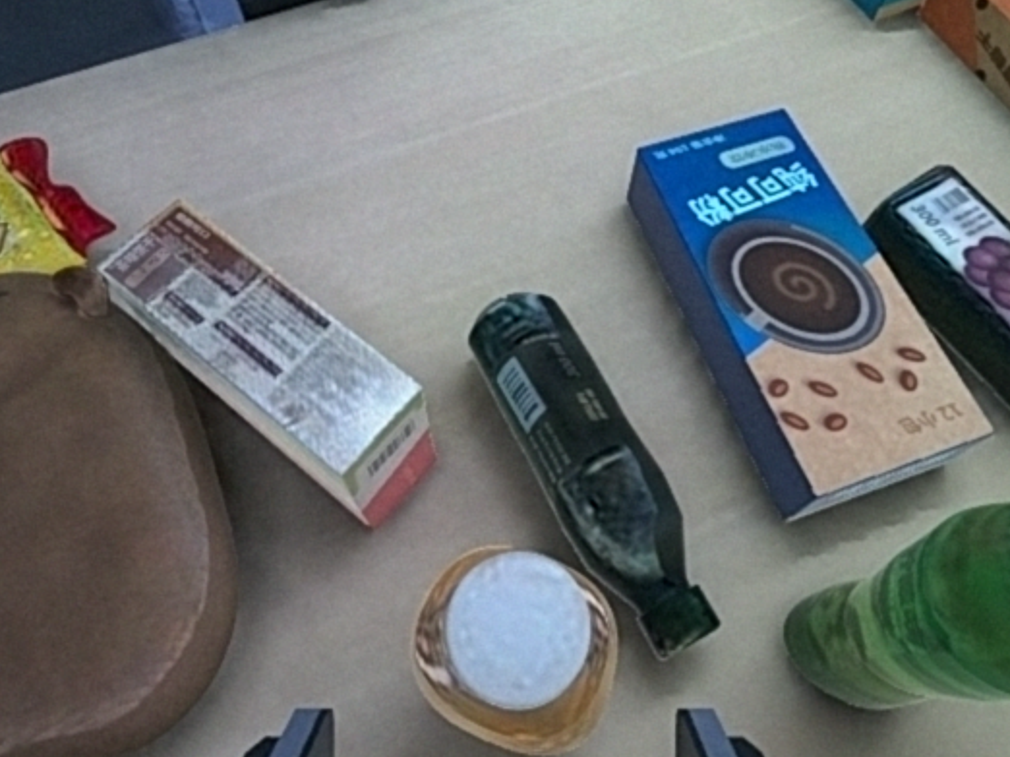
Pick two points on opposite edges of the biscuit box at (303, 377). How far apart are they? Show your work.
Real size ≈ 17.1 cm
Endpoints: (137, 232), (419, 478)
Size in the image = √((419 - 137)² + (478 - 232)²) = 374 px
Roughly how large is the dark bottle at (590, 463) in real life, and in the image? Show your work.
Real size ≈ 15.4 cm
Endpoints: (495, 300), (669, 598)
Size in the image = √((669 - 495)² + (598 - 300)²) = 345 px
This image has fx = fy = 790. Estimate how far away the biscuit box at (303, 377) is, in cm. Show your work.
Depth = focal length · real size / size in the image = 790 · 17.1 / 374 = 36.1 cm
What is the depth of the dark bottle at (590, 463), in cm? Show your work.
Depth = focal length · real size / size in the image = 790 · 15.4 / 345 = 35.3 cm
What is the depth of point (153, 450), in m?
0.34
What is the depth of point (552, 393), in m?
0.36
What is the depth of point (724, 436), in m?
0.41
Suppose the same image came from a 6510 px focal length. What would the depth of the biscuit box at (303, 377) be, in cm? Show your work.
Depth = focal length · real size / size in the image = 6510 · 17.1 / 374 = 297.6 cm
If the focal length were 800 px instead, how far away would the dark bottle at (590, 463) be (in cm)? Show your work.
Depth = focal length · real size / size in the image = 800 · 15.4 / 345 = 35.7 cm
